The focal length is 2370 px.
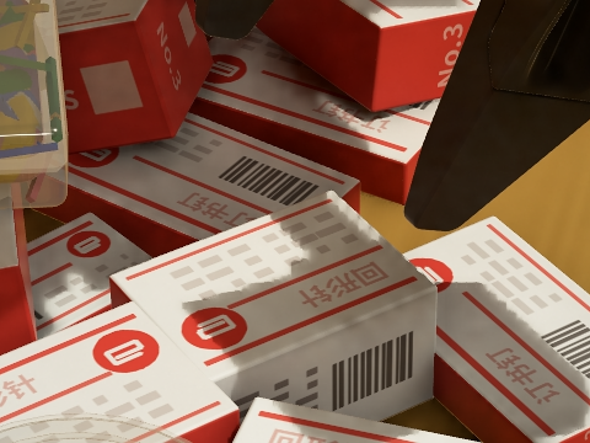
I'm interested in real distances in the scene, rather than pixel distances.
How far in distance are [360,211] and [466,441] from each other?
113 mm

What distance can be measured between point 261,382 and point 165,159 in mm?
92

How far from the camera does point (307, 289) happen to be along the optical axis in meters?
0.46

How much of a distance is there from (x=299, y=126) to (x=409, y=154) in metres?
0.03

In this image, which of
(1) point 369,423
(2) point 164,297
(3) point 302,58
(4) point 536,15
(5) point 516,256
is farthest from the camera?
(3) point 302,58

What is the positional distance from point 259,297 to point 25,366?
0.156 ft

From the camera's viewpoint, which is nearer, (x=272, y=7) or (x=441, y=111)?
(x=441, y=111)

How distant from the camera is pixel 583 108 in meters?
0.41

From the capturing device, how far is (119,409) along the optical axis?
0.43m

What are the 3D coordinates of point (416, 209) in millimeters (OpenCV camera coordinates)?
(21, -2, 414)

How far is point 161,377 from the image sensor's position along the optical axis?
438 millimetres

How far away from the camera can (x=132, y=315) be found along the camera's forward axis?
45.2cm

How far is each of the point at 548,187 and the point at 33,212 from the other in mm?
115

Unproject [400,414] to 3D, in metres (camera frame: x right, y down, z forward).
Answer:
(0.021, 0.038, 0.472)

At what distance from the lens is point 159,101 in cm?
51.2

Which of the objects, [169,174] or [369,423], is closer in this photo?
[369,423]

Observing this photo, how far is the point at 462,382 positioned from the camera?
46.2cm

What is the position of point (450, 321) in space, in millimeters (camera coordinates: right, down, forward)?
(31, 20, 475)

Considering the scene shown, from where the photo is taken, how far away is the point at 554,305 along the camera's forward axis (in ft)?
1.57

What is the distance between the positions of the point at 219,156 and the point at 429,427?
88mm

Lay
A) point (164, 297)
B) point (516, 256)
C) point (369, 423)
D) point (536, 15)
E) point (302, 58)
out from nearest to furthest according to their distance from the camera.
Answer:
point (536, 15) → point (369, 423) → point (164, 297) → point (516, 256) → point (302, 58)

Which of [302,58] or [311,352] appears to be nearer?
[311,352]

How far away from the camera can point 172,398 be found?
433 millimetres
